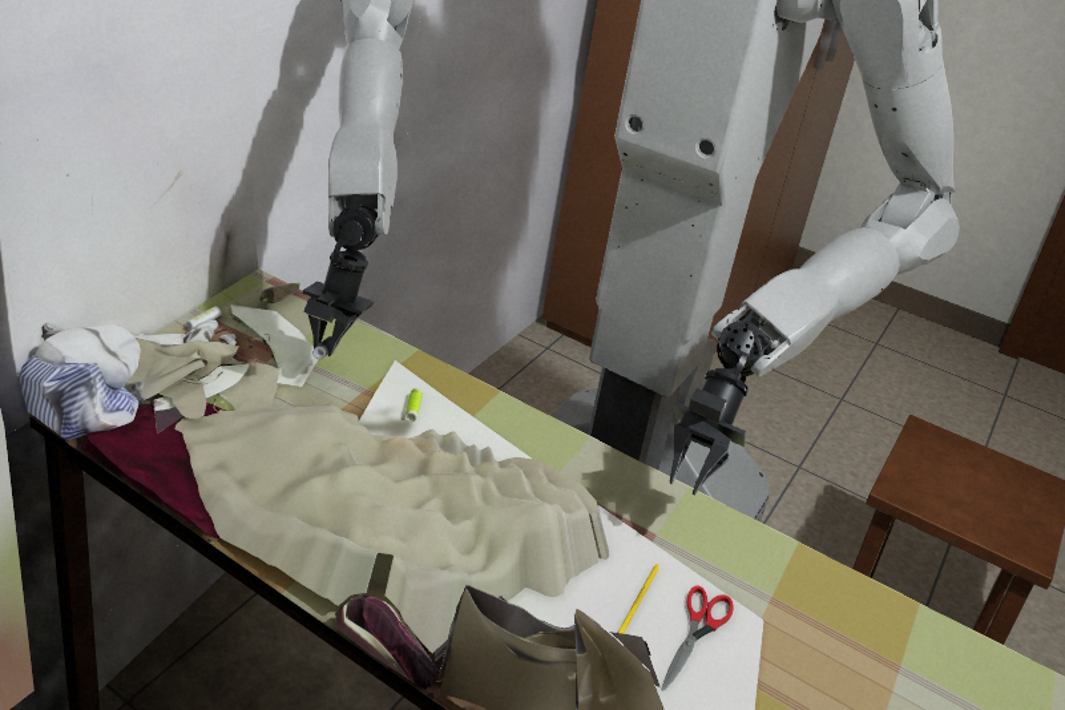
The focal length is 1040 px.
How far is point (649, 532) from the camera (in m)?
1.51
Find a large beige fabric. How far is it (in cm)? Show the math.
Location: (400, 492)
Edge pixels: (190, 455), (566, 584)
Span in the image = √((566 − 190)² + (584 − 455)²) = 398 px
Actual span ≈ 56.4 cm
Distance from the camera = focal length × actual span ÷ span in the image = 1040 × 56.4 ÷ 398 = 147.4 cm
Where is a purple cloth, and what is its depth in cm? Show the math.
Location: (414, 664)
Edge pixels: (345, 604), (434, 670)
Span in the image = √((434 − 345)² + (670 − 604)²) = 111 px
Actual span ≈ 13.3 cm
Distance from the camera = focal length × actual span ÷ span in the image = 1040 × 13.3 ÷ 111 = 124.6 cm
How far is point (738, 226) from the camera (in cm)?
179.2
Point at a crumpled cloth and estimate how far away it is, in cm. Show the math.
Location: (77, 347)
Edge pixels: (41, 327), (137, 366)
Span in the image = √((137 − 41)² + (366 − 327)²) = 104 px
Actual span ≈ 15.8 cm
Distance from the camera = focal length × actual span ÷ span in the image = 1040 × 15.8 ÷ 104 = 158.0 cm
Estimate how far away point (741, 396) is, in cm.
145.7
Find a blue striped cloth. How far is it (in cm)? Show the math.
Location: (72, 415)
Edge pixels: (27, 361), (114, 427)
Span in the image = √((114 − 27)² + (427 − 361)²) = 109 px
Actual span ≈ 17.0 cm
Distance from the camera = focal length × actual span ÷ span in the image = 1040 × 17.0 ÷ 109 = 162.2 cm
